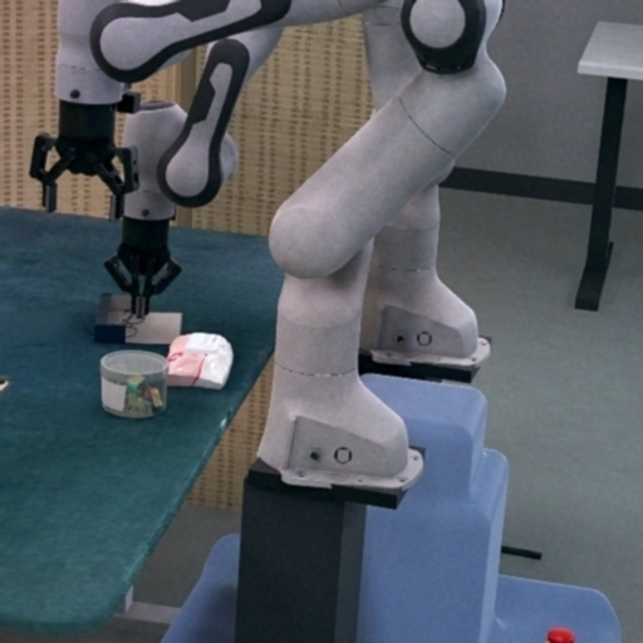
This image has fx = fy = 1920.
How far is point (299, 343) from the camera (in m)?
2.495
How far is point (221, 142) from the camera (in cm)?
286.2
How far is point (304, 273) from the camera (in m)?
2.395
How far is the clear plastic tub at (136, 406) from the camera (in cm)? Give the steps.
Actual size ≈ 9.1 cm
Edge pixels: (101, 395), (165, 398)
Size in pixels = √((165 − 101)² + (398 − 395)²) = 64 px
Distance from the camera = focal length × actual size / size in pixels = 1920 × 9.1 / 64 = 273.0 cm
